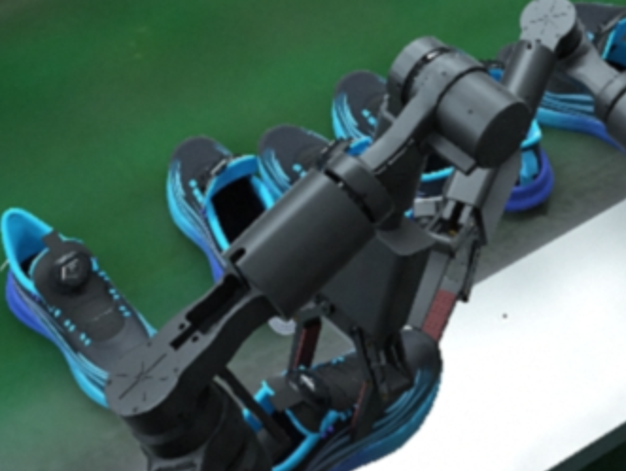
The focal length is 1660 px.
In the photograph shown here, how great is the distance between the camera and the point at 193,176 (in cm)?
189.3

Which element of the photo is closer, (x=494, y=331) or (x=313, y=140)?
(x=494, y=331)

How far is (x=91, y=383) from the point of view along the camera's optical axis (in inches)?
69.58

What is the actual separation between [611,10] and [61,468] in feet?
2.83

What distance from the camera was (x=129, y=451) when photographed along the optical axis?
68.63 inches

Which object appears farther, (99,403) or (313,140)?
(313,140)

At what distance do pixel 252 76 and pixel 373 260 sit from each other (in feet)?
2.50

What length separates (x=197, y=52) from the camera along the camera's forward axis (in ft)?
6.94

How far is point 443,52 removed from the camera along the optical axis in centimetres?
126.9

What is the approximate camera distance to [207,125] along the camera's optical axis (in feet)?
6.67

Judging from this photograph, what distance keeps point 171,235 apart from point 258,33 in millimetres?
342

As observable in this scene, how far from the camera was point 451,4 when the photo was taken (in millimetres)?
2139

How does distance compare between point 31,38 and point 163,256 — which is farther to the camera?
point 31,38

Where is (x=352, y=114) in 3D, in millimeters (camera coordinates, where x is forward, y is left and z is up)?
(1954, -47, 142)

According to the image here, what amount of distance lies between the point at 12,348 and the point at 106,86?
0.41 meters

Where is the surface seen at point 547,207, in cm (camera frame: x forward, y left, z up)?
(191.4, -27.1, 3.3)

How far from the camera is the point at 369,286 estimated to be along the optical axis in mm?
1377
